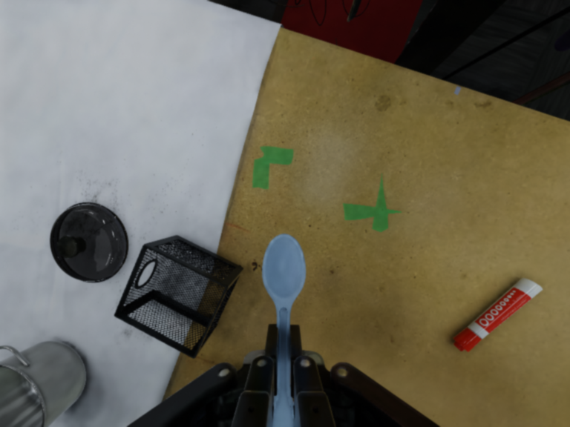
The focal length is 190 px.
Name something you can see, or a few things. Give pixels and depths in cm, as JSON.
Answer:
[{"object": "red marker", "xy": [478, 326], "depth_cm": 24.1}, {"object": "black box", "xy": [121, 315], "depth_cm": 23.1}, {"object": "black pot lid", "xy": [75, 236], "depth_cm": 27.5}]

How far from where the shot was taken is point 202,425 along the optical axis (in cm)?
8.6

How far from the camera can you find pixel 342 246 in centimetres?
26.3

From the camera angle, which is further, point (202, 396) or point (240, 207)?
point (240, 207)

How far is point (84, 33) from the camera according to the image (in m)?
0.278

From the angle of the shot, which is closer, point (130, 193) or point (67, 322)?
point (130, 193)

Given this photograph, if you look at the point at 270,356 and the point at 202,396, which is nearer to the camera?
the point at 202,396

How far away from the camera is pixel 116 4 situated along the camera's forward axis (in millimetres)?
271

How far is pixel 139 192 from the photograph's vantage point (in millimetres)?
284

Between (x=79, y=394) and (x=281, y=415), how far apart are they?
0.391 metres

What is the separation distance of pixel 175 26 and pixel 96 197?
0.273m

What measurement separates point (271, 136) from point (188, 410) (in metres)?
0.265

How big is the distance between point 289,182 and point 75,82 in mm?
353

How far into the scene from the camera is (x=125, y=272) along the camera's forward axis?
0.293m

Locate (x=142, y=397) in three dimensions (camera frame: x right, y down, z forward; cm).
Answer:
(-22.6, 29.3, 30.3)

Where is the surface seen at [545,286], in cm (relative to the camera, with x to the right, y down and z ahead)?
(33.2, 9.3, 24.3)

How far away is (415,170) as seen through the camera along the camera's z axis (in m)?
0.249

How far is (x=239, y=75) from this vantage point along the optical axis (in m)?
0.259
